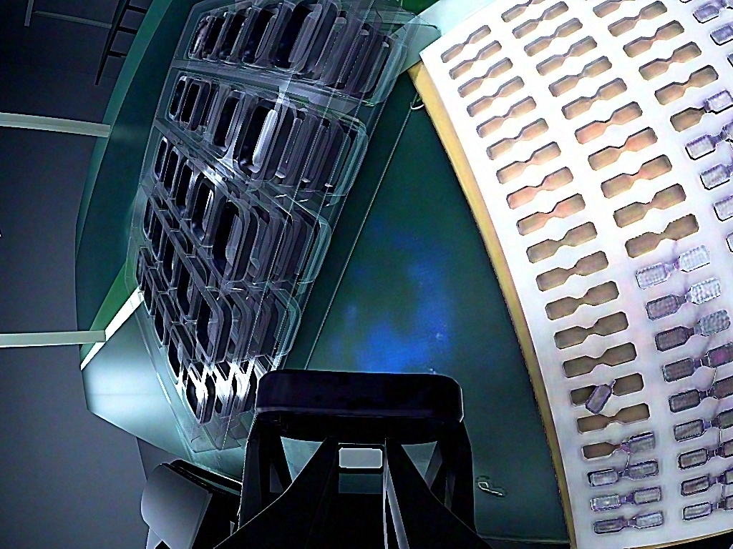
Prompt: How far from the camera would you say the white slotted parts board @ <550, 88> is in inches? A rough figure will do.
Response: 6 in.

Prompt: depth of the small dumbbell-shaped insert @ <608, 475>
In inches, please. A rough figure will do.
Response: 6 in.

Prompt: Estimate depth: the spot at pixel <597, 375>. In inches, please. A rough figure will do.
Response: 6 in.

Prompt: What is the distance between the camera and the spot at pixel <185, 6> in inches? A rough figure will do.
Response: 26 in.

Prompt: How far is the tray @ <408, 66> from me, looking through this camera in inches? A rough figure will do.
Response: 8 in.

